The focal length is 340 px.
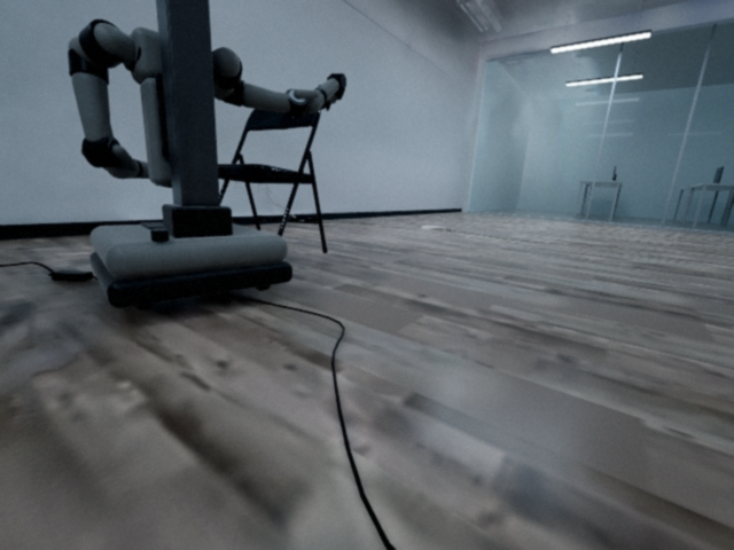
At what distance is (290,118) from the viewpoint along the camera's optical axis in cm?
168.0

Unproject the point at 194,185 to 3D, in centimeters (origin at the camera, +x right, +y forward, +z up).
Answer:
(-47.5, 94.1, 24.8)

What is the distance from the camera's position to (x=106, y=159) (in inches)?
38.31

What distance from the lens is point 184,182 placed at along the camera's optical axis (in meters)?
0.92

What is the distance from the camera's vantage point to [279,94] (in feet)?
4.12

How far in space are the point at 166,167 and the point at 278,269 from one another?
436mm

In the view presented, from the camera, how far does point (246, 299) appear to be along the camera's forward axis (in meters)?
1.10

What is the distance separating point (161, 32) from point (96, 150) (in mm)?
366

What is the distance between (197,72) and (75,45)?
1.123 feet

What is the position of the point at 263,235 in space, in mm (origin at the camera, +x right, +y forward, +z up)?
(-322, 1061, 123)

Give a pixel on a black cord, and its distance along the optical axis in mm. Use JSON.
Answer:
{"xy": [380, 528], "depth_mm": 371}

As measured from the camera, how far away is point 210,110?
929 mm

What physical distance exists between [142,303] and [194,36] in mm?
687

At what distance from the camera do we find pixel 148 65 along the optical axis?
0.93 m

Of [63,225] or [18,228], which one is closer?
[18,228]

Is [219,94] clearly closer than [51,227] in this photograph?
Yes

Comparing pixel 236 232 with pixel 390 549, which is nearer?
pixel 390 549

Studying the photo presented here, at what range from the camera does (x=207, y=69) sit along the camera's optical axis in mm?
903

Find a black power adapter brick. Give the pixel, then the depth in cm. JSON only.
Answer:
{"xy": [76, 276], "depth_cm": 118.6}
